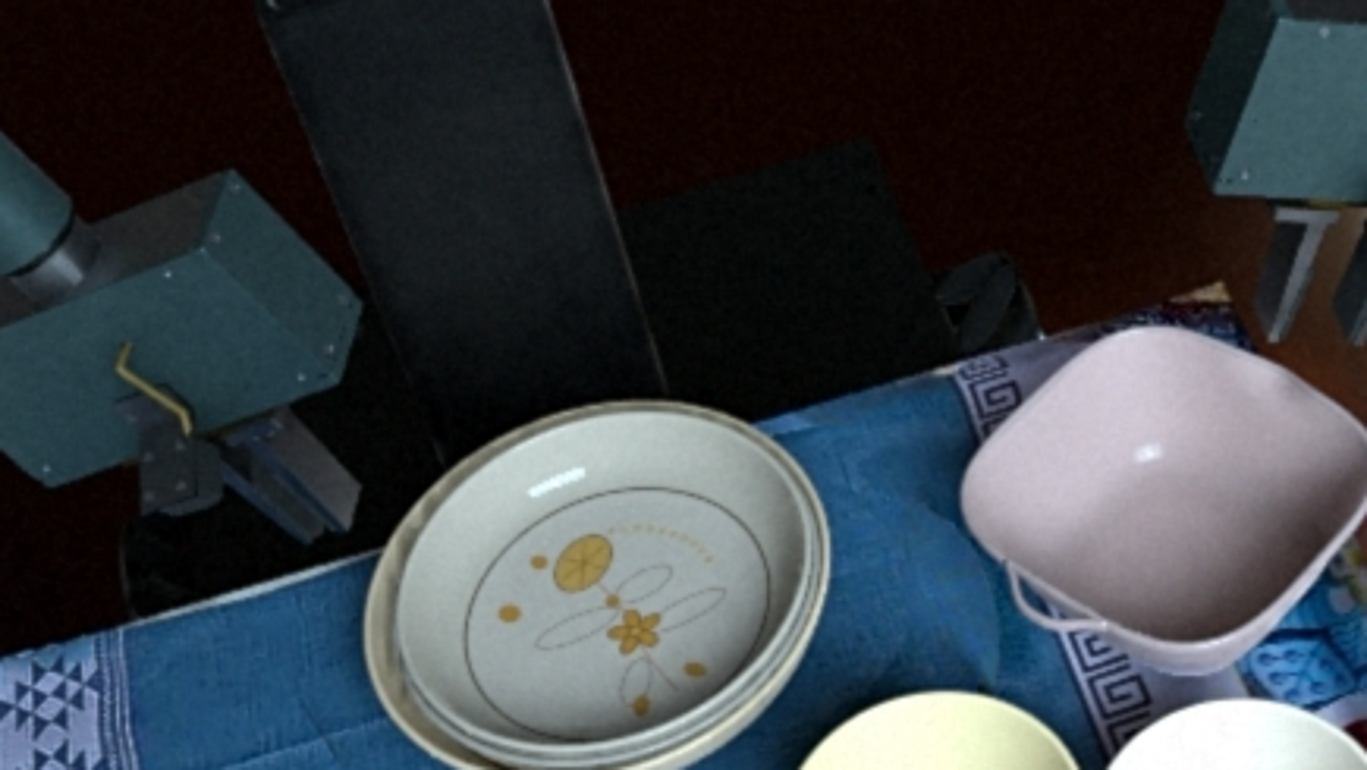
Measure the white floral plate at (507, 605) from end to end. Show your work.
Actual size ≈ 18.3 cm
Edge pixels: (411, 681), (797, 488)
Size in pixels = √((797 − 411)² + (681 − 488)²) = 432 px
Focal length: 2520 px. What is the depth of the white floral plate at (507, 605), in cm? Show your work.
Distance from the camera = focal length × actual size ÷ size in pixels = 2520 × 18.3 ÷ 432 = 106.8 cm
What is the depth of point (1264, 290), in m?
1.03
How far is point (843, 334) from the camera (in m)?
1.81
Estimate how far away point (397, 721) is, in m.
1.05
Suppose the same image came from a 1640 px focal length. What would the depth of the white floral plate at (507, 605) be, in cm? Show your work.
Distance from the camera = focal length × actual size ÷ size in pixels = 1640 × 18.3 ÷ 432 = 69.5 cm
